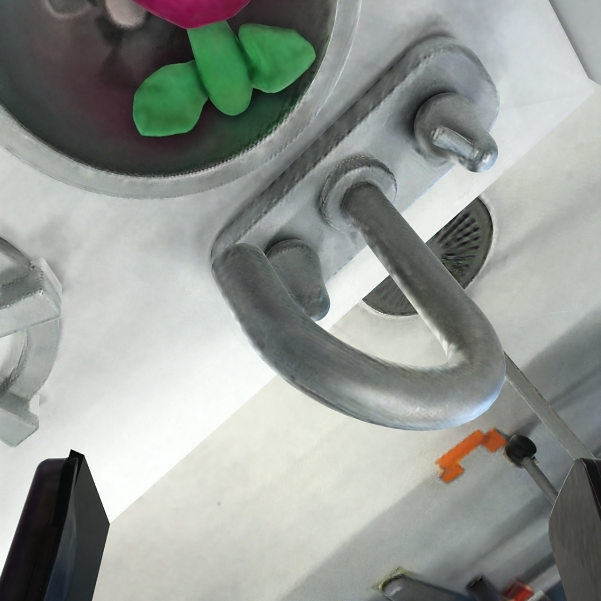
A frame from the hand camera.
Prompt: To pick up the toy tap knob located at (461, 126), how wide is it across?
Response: Best guess: 1.0 inches.

